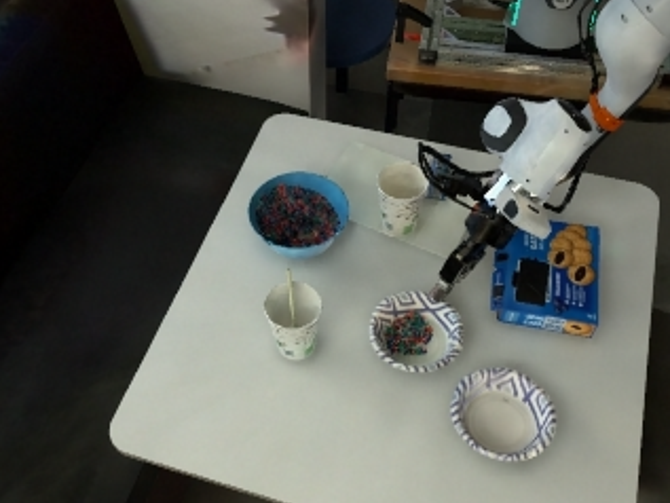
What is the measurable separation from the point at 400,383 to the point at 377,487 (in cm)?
17.1

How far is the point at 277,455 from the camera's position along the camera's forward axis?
1.187m

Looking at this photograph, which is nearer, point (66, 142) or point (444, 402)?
point (444, 402)

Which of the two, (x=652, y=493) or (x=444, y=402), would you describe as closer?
(x=444, y=402)

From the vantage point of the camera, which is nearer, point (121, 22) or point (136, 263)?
point (136, 263)

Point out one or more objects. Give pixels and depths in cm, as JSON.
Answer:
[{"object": "empty patterned paper bowl", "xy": [482, 415], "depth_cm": 122.3}, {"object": "paper cup", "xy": [398, 203], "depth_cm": 134.8}, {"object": "blue bowl", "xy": [301, 178], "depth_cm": 144.9}]

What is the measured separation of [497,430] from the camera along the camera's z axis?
1.209 meters

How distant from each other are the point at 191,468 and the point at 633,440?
0.647 m

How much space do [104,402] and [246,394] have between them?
1.339 feet

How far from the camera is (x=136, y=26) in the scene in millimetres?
1959

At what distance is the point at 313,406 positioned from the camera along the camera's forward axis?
4.050 ft

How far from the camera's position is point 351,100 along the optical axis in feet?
9.047

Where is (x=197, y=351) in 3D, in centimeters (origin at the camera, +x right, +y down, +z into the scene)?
(-22.1, 16.2, 129.4)

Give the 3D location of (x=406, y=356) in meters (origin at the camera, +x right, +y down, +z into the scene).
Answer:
(0.114, 0.166, 1.286)

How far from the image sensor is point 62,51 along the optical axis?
175.7cm

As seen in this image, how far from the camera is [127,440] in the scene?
3.941ft

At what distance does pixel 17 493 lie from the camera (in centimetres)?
140.8

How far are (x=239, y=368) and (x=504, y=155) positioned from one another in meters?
0.529
